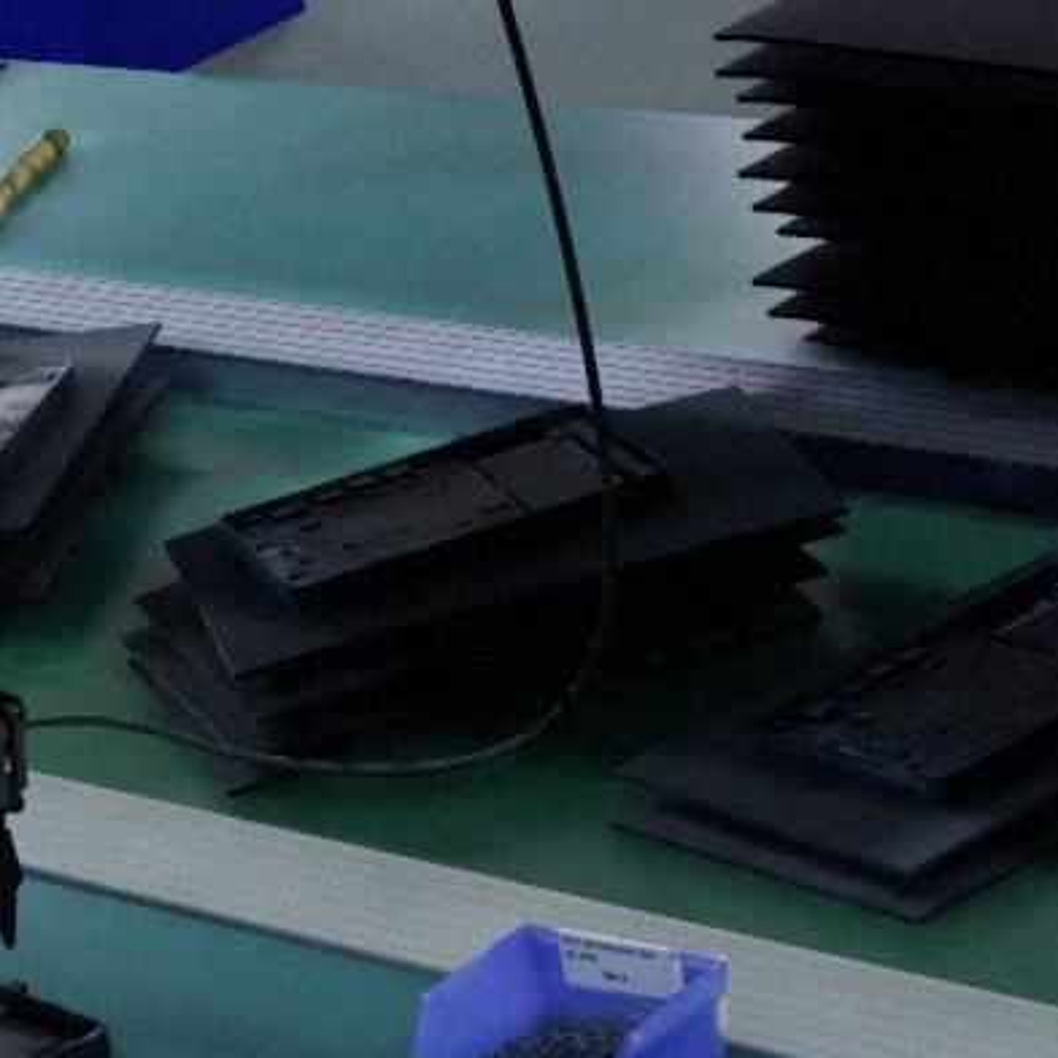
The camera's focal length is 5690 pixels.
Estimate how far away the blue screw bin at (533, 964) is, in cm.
244.4
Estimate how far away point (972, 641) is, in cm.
278.6
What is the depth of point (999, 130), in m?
3.05
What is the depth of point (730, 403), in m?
3.08
